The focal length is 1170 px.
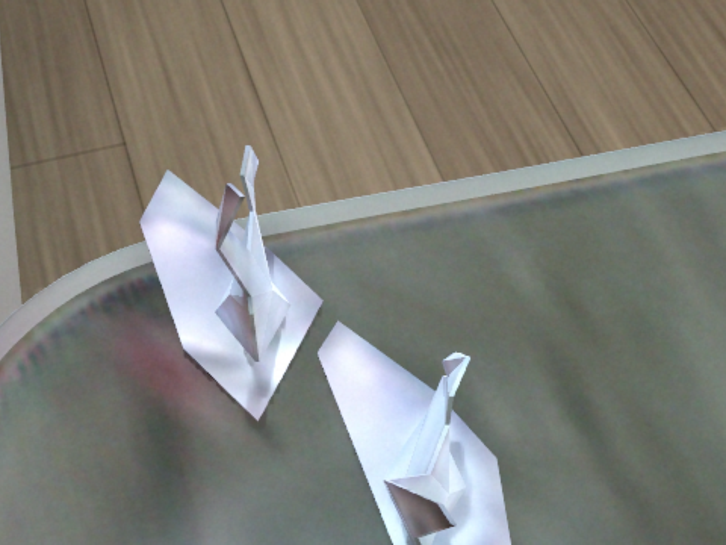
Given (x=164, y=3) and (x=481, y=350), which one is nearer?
(x=481, y=350)

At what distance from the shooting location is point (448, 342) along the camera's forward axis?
19.5 cm

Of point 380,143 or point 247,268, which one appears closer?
point 247,268

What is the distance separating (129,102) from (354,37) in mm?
263

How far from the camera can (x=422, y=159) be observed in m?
1.21

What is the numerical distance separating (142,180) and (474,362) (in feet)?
3.34

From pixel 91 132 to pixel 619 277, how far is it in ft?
3.51

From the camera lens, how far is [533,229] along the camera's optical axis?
0.689 feet

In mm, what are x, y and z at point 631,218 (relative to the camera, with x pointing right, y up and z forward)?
(48, 10, 212)

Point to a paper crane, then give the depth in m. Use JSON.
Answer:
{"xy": [448, 500], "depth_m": 0.167}

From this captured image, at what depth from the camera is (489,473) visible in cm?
17.9

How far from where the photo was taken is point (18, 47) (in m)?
1.28

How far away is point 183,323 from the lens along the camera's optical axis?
0.19m

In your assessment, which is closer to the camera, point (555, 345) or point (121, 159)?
point (555, 345)

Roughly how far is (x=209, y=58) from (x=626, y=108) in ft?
1.50

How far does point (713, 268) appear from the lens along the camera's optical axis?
0.21 m

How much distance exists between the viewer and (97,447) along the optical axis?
0.18 m

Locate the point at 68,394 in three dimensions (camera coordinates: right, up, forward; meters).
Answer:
(-0.047, -0.020, 0.187)
